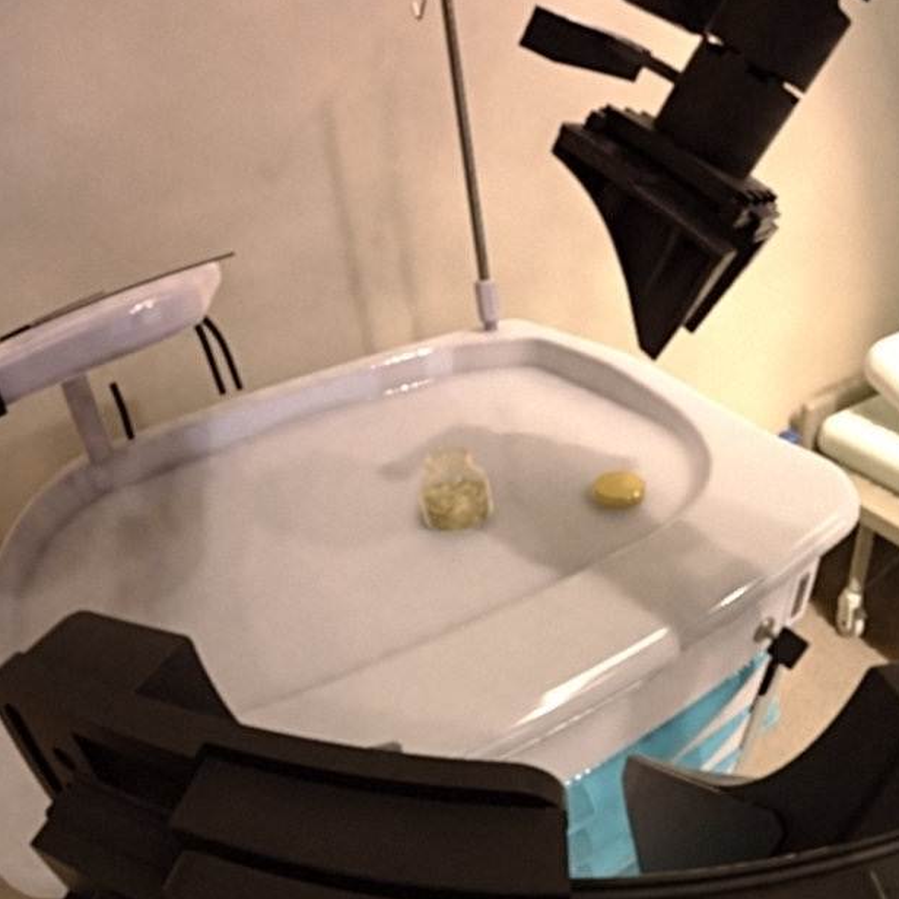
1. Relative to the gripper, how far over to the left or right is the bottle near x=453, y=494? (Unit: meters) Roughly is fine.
0.04 m left.
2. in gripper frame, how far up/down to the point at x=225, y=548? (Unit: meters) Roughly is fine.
0.05 m down.
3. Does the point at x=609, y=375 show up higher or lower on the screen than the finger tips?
Higher.
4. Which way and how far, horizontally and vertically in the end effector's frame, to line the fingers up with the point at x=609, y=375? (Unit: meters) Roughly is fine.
0.08 m right and 0.05 m up.
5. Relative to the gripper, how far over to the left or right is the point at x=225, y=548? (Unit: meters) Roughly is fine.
0.22 m left.
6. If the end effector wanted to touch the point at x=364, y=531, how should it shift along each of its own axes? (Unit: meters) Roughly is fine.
0.11 m left, 0.03 m down and 0.22 m forward.
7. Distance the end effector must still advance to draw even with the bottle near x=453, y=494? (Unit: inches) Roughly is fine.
8 in.
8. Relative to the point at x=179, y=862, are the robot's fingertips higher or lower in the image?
Higher.
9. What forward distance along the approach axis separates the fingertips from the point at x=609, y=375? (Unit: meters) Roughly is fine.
0.40 m.
